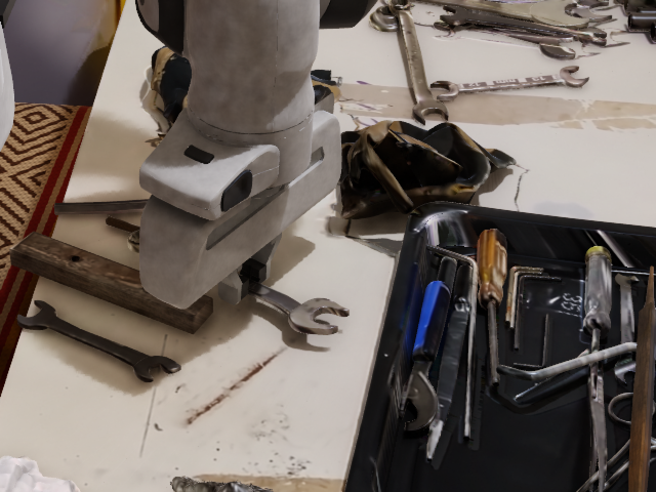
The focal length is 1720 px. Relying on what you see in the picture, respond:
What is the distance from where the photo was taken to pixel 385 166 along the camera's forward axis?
1.318m

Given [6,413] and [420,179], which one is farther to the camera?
[420,179]

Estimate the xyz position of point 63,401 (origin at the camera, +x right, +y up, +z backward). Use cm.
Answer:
(-18.4, -10.8, -119.6)

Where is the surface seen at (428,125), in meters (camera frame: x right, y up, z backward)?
(0.088, 0.105, -1.496)

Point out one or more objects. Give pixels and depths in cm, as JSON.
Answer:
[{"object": "rectangular block", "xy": [127, 292], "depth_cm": 127.0}, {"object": "dark spanner", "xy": [40, 319], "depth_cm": 126.0}, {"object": "orange handled screwdriver", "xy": [489, 239], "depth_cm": 130.5}, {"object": "grey combination spanner", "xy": [311, 311], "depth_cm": 125.3}]

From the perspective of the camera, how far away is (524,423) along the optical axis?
117.1 centimetres

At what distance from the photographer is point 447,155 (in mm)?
1389

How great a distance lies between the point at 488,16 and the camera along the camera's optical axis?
1.633 meters

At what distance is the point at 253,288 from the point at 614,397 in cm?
27.8

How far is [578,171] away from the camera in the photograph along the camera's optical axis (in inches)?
56.84

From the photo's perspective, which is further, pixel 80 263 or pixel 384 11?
pixel 384 11

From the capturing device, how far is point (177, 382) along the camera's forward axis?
1.215m

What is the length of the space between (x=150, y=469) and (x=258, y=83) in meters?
0.266

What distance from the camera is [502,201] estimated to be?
1406 mm

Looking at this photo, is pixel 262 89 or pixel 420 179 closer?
pixel 262 89

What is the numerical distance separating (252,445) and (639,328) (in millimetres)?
294

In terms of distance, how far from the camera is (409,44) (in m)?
1.583

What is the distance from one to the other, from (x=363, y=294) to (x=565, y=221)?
166mm
